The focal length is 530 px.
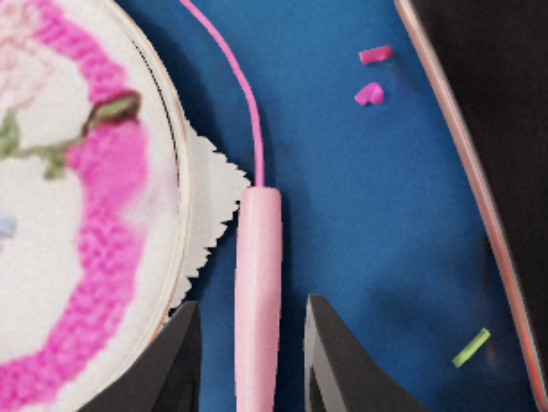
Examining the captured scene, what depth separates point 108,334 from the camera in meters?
0.144

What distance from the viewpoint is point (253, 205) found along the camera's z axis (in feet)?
0.503

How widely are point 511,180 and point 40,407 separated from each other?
0.164 m

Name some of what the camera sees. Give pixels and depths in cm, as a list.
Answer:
- embroidery hoop (68, 253): 14.7 cm
- pink yarn strand (237, 68): 16.8 cm

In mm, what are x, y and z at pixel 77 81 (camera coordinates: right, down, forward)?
(-57, -37, 146)

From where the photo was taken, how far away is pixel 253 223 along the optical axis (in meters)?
0.152

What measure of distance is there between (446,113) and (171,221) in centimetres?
9.2

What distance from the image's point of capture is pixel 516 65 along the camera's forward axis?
0.163m

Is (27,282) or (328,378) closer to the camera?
(328,378)

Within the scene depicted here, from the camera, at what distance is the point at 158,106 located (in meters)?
0.144

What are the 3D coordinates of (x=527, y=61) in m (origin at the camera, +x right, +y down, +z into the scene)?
(0.087, -0.050, 0.164)

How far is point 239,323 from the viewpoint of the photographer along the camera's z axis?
0.495 feet

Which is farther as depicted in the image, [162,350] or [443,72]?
[443,72]

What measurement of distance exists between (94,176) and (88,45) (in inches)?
1.52

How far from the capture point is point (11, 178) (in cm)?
14.6

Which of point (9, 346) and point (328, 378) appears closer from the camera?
point (328, 378)

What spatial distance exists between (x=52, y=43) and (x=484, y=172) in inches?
5.41

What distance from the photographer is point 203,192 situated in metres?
0.156
